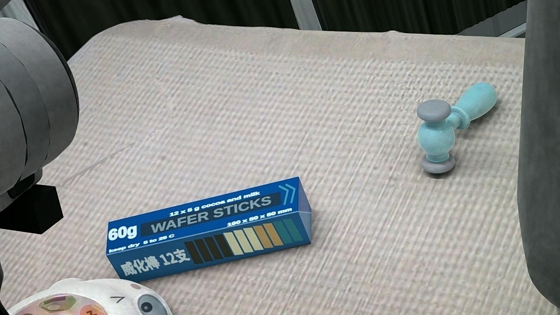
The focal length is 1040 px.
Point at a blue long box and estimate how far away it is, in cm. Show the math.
Location: (202, 226)
Edges: (107, 257), (311, 208)
Size in the image = sqrt((311 - 107)^2 + (257 - 208)^2) = 210 px
True size: about 21.4 cm
Depth = focal length * true size / size in the image = 1040 * 21.4 / 210 = 106.0 cm
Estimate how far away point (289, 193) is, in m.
1.04
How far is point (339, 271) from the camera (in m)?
1.02
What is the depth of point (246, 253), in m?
1.06
